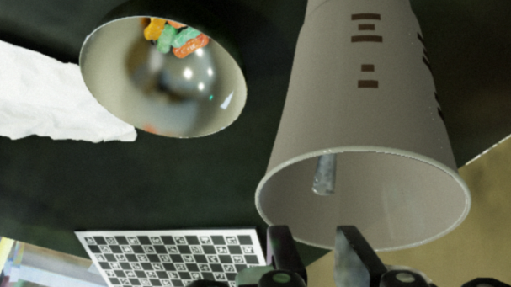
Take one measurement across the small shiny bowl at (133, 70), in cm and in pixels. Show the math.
Real size ≈ 12.3 cm
Edge pixels: (92, 28), (244, 104)
Apparent size = sqrt((244 - 92)^2 + (104 - 28)^2) = 170 px
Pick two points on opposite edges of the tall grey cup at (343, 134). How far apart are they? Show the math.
Real size ≈ 14.4 cm
Edge pixels: (306, 11), (379, 252)
Apparent size = sqrt((379 - 306)^2 + (252 - 11)^2) = 252 px
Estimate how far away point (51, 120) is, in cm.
49.6
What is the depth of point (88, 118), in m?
0.475
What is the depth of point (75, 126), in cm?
50.5
